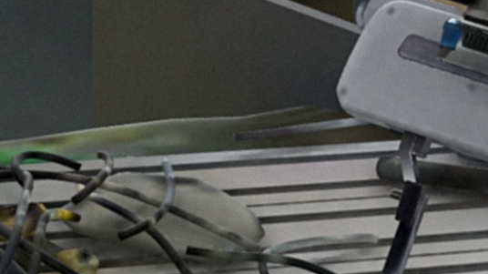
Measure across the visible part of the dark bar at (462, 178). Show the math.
True span ≈ 1.6 cm
Opposite edges: (461, 189), (464, 165)
Span in the image = √((464 − 461)² + (189 − 165)²) = 24 px
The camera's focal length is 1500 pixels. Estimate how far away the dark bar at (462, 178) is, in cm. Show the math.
Depth = focal length × true span / span in the image = 1500 × 1.6 / 24 = 100.0 cm
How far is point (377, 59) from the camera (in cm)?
89.3
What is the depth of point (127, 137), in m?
1.17
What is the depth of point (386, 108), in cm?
88.5
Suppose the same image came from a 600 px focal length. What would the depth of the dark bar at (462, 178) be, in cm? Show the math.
Depth = focal length × true span / span in the image = 600 × 1.6 / 24 = 40.0 cm
